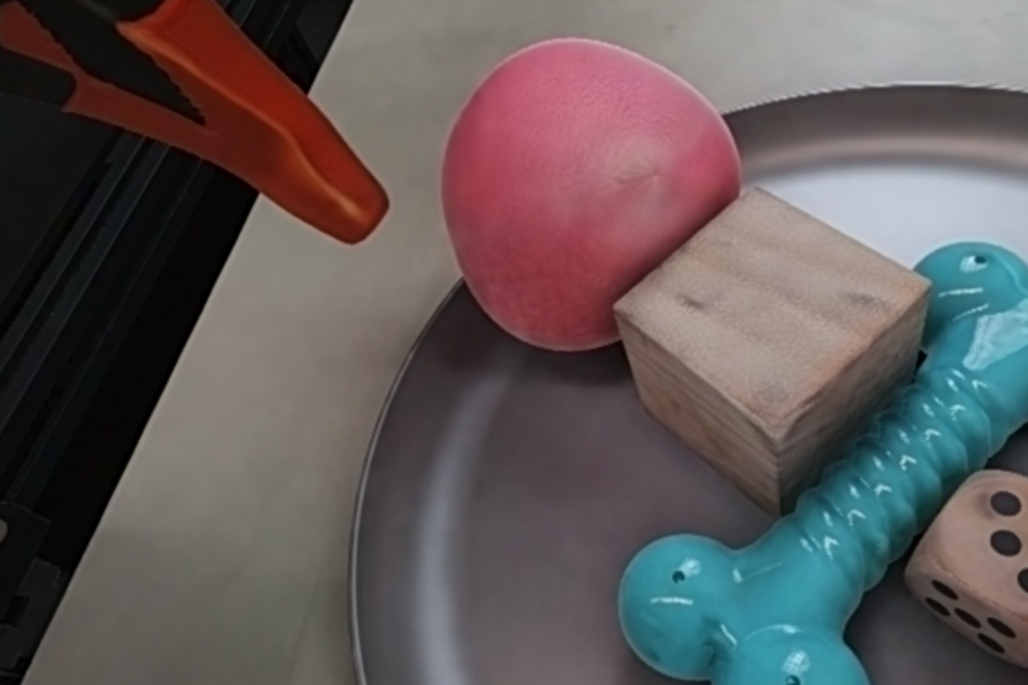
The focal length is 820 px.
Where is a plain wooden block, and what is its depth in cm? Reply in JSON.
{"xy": [749, 383], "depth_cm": 16.7}
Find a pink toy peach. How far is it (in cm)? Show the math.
Location: (555, 150)
Edge pixels: (476, 299), (667, 71)
Size in the image = √((667 - 476)² + (299 - 71)²) = 297 px
Actual size ≈ 7.3 cm
Depth = focal length × actual size / size in the image = 820 × 7.3 / 297 = 20.2 cm
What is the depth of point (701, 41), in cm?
31.2
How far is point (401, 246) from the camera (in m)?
0.294
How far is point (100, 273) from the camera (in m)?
0.362
